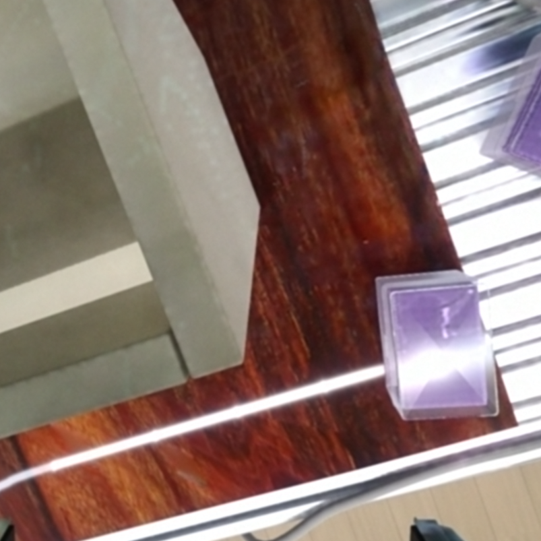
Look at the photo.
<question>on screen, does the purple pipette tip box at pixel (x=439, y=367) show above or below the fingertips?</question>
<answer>above</answer>
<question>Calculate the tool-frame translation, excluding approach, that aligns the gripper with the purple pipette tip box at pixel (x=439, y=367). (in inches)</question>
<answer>right: 8.2in, then down: 3.3in</answer>
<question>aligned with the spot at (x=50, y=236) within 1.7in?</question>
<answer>no</answer>
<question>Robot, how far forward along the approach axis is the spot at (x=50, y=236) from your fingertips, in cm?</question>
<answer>10.3cm</answer>
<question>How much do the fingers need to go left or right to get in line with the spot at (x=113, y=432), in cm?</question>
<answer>left: 11.1cm</answer>
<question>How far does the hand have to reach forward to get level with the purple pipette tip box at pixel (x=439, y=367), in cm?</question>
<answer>27.7cm</answer>
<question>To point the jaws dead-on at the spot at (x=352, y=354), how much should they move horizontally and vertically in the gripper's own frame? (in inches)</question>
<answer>right: 6.0in, then down: 3.9in</answer>
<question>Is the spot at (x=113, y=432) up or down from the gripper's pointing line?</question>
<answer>down</answer>
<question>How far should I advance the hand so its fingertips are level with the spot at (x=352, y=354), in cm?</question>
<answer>34.5cm</answer>
